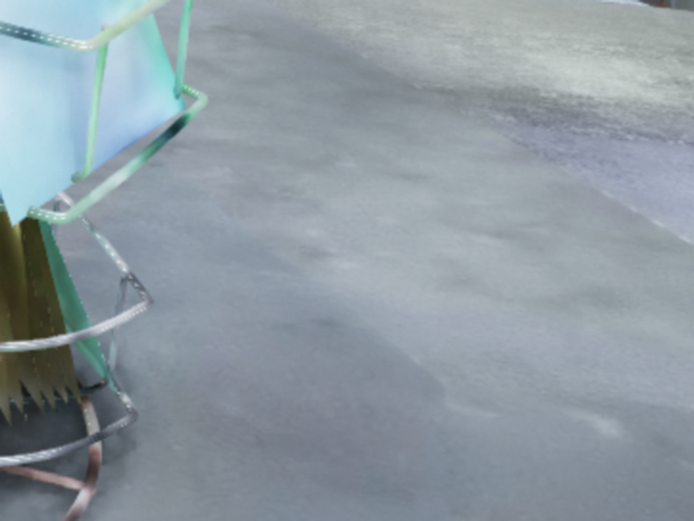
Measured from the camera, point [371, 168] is 62.7 cm away.
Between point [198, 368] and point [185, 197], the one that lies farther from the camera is point [185, 197].
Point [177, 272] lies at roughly 52.8 cm from the camera.
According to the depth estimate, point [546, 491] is 46.6 cm from the camera.
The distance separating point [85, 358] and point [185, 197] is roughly 11.7 cm.
